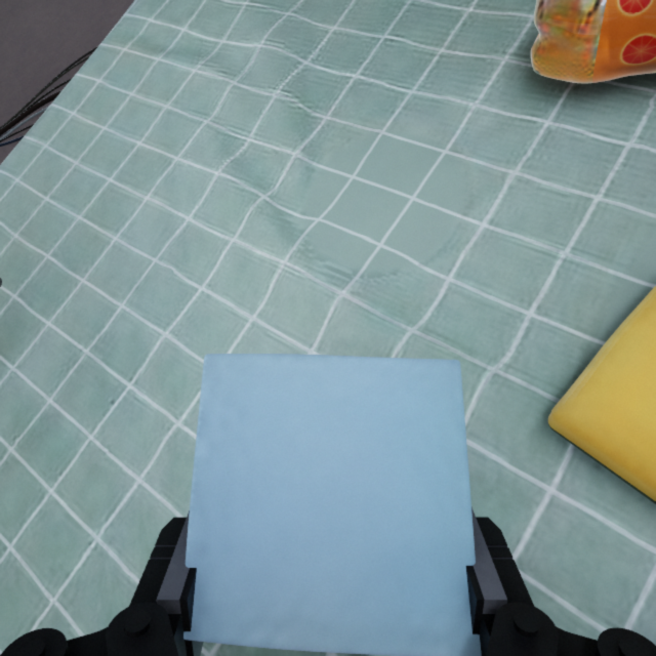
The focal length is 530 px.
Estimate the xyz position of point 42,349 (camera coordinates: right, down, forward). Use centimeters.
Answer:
(-20.1, 1.5, 37.2)

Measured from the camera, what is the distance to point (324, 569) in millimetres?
122

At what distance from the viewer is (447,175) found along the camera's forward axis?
0.324 metres

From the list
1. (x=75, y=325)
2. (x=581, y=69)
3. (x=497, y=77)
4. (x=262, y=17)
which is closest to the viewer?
(x=581, y=69)

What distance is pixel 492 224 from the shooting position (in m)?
0.302

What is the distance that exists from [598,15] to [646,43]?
0.029m

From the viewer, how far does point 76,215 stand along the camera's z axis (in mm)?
416

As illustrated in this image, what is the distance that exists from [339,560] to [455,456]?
0.038 m

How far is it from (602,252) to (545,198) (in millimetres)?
45

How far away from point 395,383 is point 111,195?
35.1cm

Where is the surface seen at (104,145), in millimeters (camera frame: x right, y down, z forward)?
(-187, -153, 440)

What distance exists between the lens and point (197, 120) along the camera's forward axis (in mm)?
417

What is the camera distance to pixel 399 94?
14.34 inches

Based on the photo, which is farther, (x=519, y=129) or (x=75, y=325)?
(x=75, y=325)

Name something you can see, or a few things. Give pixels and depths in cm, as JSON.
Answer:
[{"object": "light blue cube", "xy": [357, 568], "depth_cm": 12.2}]

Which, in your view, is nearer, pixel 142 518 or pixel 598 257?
pixel 598 257

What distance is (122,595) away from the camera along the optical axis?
0.285m

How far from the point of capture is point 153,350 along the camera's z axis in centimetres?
34.2
